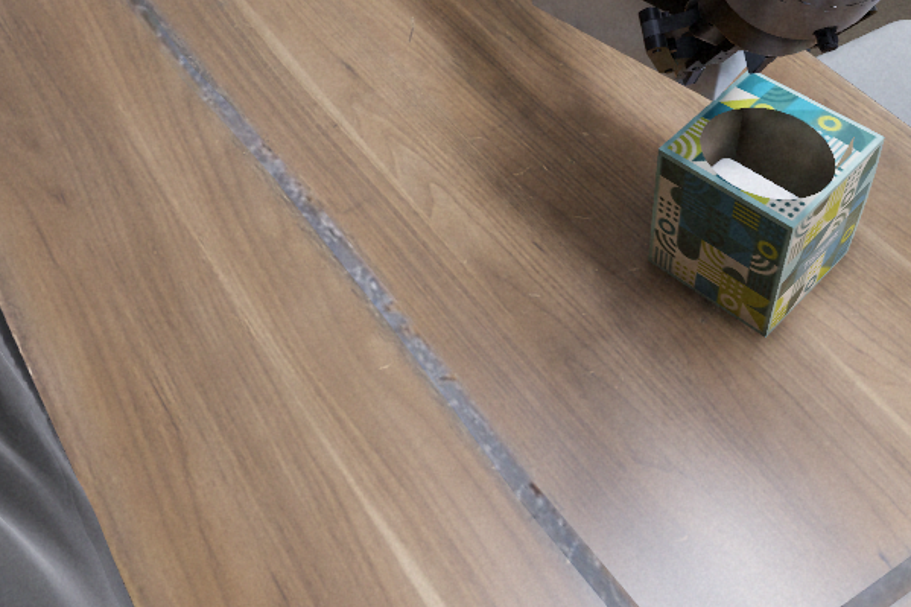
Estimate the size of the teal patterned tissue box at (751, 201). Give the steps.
Actual size ≈ 16.7 cm
Edge pixels: (694, 290), (816, 103)
Size in the image = sqrt((816 - 694)^2 + (290 - 103)^2) = 223 px
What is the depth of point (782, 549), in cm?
71.2
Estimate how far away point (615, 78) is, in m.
1.002
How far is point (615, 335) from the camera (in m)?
0.829
